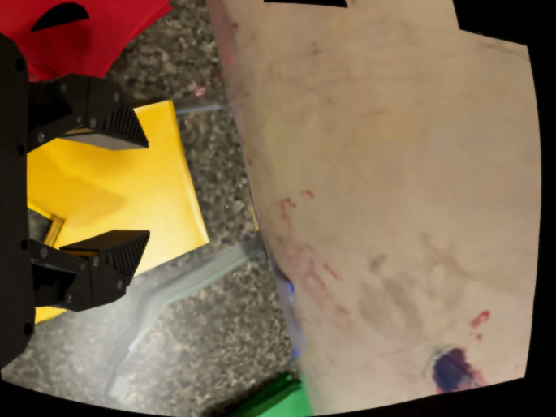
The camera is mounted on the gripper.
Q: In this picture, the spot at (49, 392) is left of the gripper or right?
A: left
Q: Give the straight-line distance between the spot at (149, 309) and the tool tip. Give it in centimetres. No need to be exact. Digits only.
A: 14
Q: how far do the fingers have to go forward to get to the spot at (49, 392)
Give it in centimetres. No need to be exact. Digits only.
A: 1
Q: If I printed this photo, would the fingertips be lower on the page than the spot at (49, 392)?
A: no
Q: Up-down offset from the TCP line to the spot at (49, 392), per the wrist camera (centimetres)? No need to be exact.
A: down: 20
